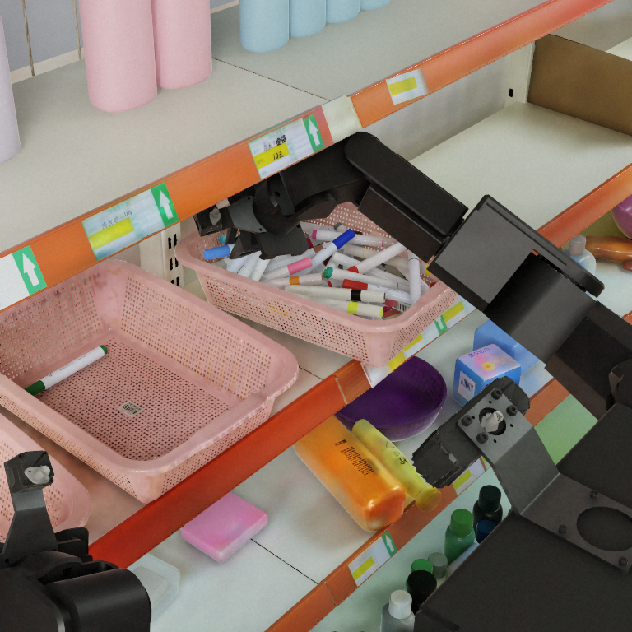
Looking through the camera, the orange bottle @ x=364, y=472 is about 5.5 feet away.
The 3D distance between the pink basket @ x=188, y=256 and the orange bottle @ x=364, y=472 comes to 1.5 feet.
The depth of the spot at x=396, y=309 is 4.7 feet.
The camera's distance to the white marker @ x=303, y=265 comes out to 4.7 feet.
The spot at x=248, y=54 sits 4.2 feet from the camera.
